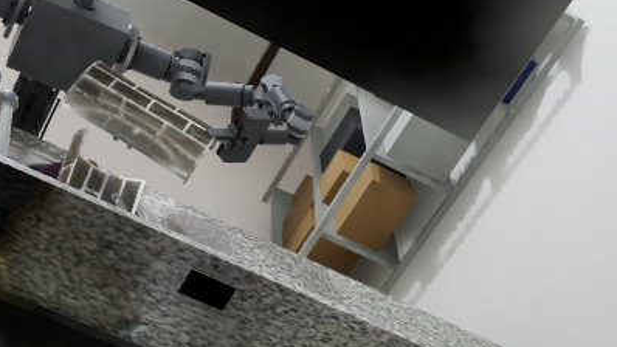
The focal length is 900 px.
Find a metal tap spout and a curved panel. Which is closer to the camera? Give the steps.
Metal tap spout: at (8, 101), depth ≈ 205.5 cm
Curved panel: at (143, 132), depth ≈ 228.4 cm
Compare the depths: 205.5 < 228.4
Closer to the camera: metal tap spout
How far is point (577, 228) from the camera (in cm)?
283.6
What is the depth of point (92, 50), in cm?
269.6
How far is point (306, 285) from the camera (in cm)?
263.6
